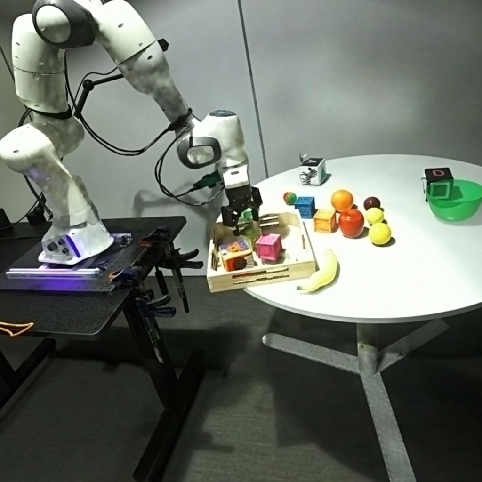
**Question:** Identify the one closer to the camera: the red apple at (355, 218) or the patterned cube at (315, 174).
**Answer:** Of the red apple at (355, 218) and the patterned cube at (315, 174), the one in front from the camera's view is the red apple.

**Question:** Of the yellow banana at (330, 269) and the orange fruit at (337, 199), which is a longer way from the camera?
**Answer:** For the yellow banana at (330, 269) versus the orange fruit at (337, 199), the deeper object is the orange fruit.

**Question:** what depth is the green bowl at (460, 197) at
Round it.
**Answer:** From where the picture was taken, the green bowl at (460, 197) is about 1.2 m away.

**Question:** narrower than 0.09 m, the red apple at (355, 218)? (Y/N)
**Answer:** Y

